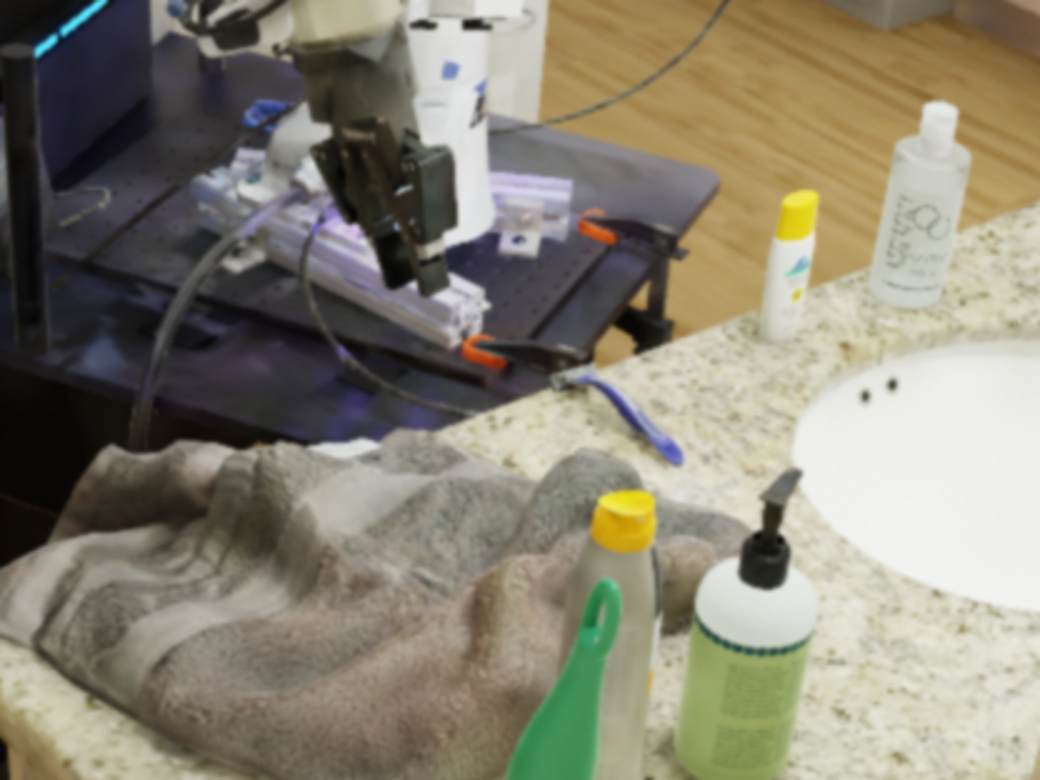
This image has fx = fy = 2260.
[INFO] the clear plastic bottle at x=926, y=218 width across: 0.06 m
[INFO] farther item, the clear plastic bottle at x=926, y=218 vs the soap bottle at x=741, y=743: the clear plastic bottle
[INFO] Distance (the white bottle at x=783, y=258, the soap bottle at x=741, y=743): 0.51 m
